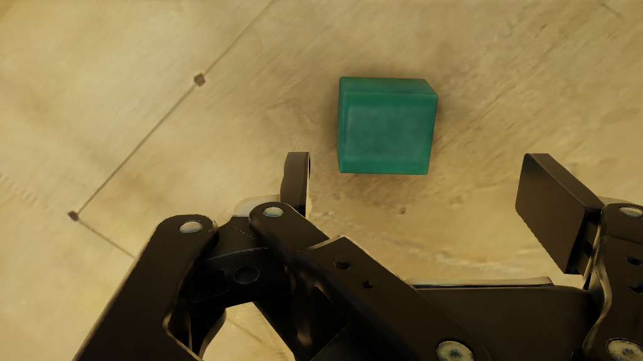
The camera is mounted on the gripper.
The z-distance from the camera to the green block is 8.1 inches.
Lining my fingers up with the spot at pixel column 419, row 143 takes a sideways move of 0.5 inches right.
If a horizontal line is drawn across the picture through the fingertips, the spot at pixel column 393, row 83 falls above it.
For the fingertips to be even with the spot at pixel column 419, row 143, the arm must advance 1.7 inches.
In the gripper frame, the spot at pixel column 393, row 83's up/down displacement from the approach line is 0.5 inches up.
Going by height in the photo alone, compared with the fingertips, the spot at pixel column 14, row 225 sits lower.
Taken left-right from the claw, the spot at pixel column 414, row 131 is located 0.4 inches right.
